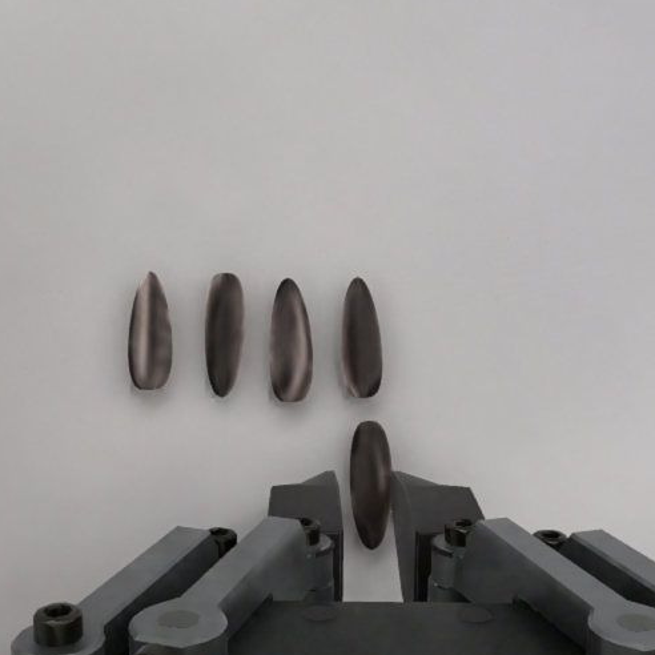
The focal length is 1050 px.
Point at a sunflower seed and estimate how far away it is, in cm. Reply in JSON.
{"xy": [378, 489], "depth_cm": 22.8}
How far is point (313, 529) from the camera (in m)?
0.160
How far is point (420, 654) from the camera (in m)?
0.124
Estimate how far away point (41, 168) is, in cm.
25.9
